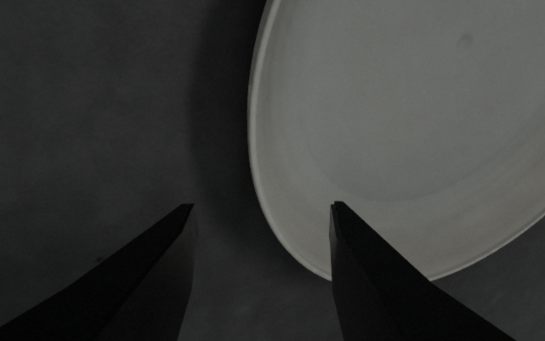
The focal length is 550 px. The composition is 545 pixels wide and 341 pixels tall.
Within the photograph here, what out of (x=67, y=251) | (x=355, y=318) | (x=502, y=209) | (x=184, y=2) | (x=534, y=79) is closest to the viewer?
(x=355, y=318)

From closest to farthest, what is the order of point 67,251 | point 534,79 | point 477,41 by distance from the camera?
point 67,251 → point 477,41 → point 534,79

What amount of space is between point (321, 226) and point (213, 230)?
0.135 feet

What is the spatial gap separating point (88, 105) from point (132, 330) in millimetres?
89

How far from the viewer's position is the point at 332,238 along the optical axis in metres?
0.114

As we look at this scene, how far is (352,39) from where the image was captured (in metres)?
0.179

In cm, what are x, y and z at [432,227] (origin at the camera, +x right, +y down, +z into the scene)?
(7.3, 2.6, 24.8)

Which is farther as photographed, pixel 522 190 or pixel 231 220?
pixel 522 190

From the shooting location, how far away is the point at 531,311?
1.275ft

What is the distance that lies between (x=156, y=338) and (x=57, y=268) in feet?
0.324

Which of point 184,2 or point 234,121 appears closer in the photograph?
point 184,2

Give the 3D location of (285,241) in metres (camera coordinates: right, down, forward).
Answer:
(0.004, 0.023, 0.180)

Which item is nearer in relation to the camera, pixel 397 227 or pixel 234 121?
pixel 234 121

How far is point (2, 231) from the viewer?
16.6cm

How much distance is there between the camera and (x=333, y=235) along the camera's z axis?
11.1cm

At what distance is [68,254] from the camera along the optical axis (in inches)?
7.12

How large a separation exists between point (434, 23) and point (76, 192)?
132 mm

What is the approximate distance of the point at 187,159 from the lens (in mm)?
182

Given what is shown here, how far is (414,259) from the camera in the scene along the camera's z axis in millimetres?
239

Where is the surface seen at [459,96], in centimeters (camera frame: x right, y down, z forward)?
(7.5, -3.0, 21.8)

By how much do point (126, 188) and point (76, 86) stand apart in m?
0.039

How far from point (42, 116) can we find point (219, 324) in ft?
0.403

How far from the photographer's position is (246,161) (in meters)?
0.193
